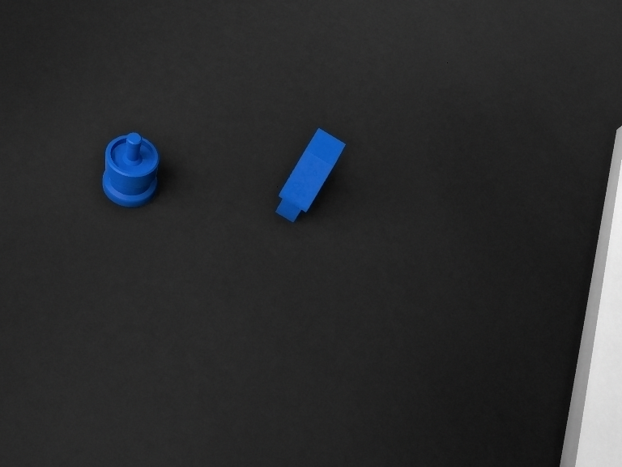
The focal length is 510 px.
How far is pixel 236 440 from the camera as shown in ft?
0.401

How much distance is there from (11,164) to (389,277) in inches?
4.38

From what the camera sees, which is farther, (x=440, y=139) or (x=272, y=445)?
(x=440, y=139)

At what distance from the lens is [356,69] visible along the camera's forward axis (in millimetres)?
202

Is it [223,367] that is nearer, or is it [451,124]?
[223,367]

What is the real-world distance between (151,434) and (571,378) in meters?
0.130

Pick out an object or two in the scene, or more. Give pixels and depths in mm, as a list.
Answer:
- blue stepped cylinder (125, 177): 129 mm
- blue rectangular block (308, 182): 143 mm

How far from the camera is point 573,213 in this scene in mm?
206

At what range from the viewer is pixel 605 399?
158mm

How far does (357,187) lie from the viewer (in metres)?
0.173

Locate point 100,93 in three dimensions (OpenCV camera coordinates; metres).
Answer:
(-0.064, -0.042, 0.155)

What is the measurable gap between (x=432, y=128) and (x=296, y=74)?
5.7 cm

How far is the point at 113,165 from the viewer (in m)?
0.128

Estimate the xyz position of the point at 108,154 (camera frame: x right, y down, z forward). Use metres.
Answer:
(-0.051, -0.020, 0.129)

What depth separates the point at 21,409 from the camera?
11.0cm

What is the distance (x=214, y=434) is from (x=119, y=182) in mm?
67

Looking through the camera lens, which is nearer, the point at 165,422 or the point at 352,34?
the point at 165,422

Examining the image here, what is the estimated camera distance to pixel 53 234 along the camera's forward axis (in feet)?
0.427
